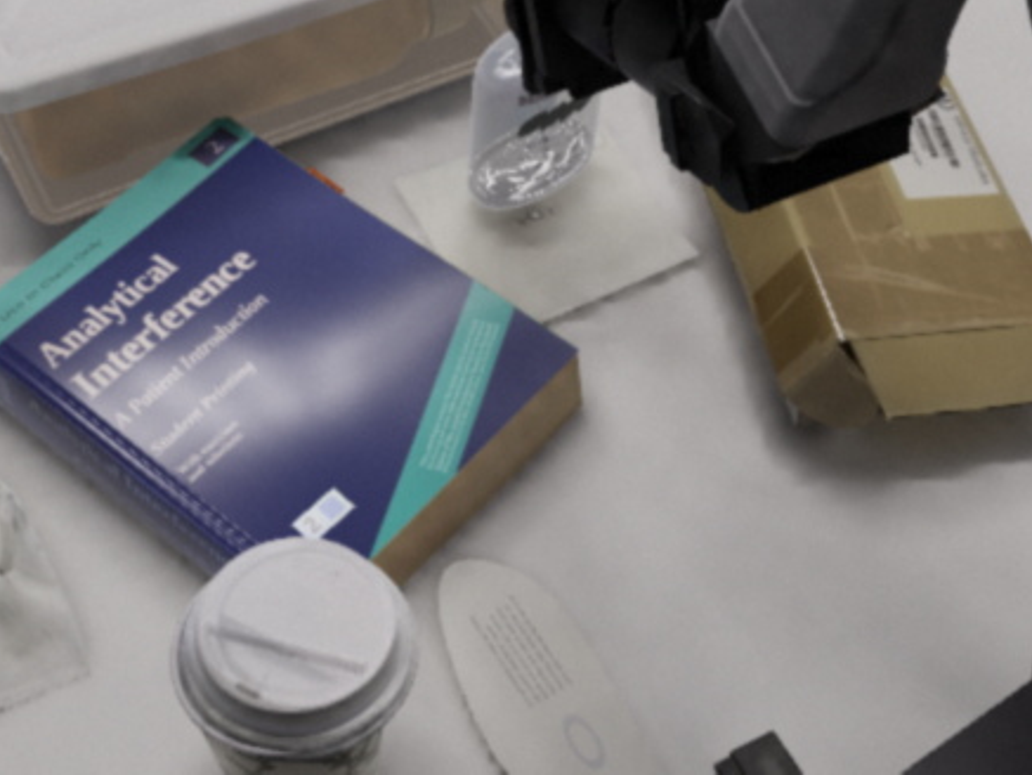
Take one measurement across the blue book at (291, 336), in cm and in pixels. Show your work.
Physical span ≈ 19.1 cm
Endpoints: (141, 520), (385, 222)
Apparent span = √((385 − 141)² + (520 − 222)²) = 385 px
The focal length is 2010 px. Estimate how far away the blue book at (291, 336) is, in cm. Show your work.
Depth = focal length × physical span / apparent span = 2010 × 19.1 / 385 = 99.7 cm
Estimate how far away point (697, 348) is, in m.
1.003
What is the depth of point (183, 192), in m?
1.017
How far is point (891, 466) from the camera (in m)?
0.955
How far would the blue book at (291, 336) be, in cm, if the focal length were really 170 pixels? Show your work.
Depth = focal length × physical span / apparent span = 170 × 19.1 / 385 = 8.4 cm
